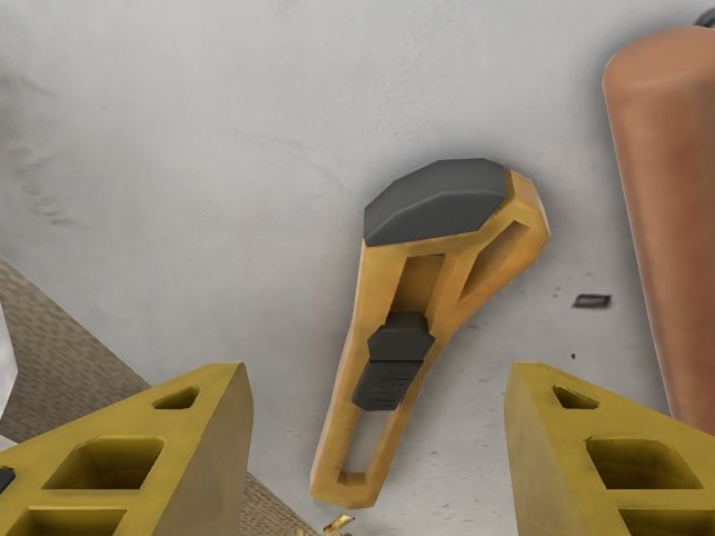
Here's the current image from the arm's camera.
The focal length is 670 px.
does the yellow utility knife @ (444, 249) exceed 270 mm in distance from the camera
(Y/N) N
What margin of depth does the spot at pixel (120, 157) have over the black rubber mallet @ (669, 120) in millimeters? 30
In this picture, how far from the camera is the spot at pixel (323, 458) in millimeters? 215
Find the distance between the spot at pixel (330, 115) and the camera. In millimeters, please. 130
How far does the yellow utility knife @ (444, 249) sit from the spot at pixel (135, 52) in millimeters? 71
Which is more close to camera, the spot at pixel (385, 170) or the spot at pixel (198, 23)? spot at pixel (198, 23)
